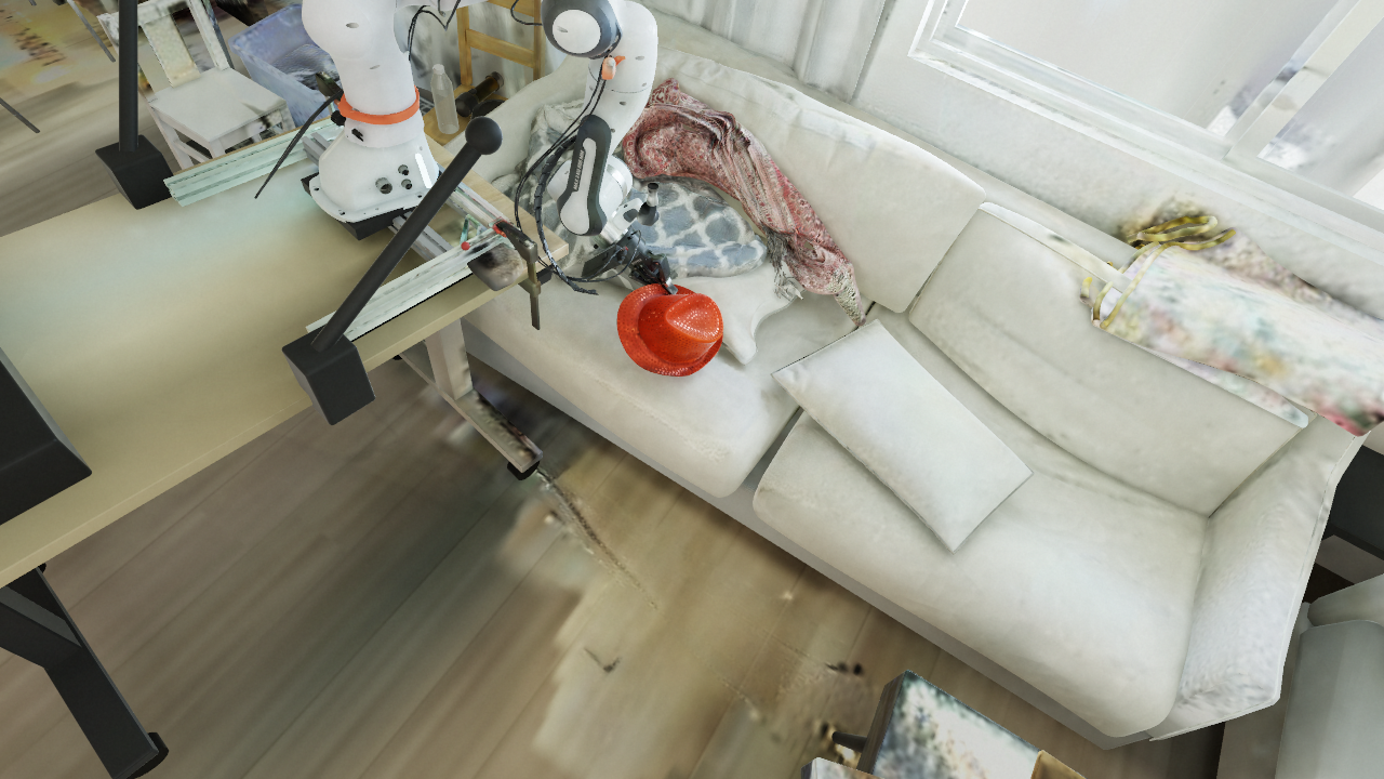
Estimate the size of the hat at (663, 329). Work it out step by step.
Actual size ≈ 22.9 cm
Endpoints: (617, 327), (723, 333)
Size in pixels = √((723 − 617)² + (333 − 327)²) = 106 px
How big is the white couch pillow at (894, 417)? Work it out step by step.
Actual size ≈ 51.7 cm
Endpoints: (822, 347), (992, 513)
Size in pixels = √((992 − 822)² + (513 − 347)²) = 238 px
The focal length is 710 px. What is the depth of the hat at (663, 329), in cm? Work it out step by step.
Depth = focal length × actual size ÷ size in pixels = 710 × 22.9 ÷ 106 = 153.4 cm
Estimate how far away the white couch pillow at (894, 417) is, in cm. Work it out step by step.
Depth = focal length × actual size ÷ size in pixels = 710 × 51.7 ÷ 238 = 154.2 cm
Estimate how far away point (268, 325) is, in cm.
114.7
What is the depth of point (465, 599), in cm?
169.1
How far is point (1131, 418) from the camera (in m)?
1.62
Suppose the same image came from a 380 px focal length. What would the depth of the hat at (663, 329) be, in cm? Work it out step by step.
Depth = focal length × actual size ÷ size in pixels = 380 × 22.9 ÷ 106 = 82.1 cm
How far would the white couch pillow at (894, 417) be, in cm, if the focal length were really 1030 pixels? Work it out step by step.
Depth = focal length × actual size ÷ size in pixels = 1030 × 51.7 ÷ 238 = 223.7 cm
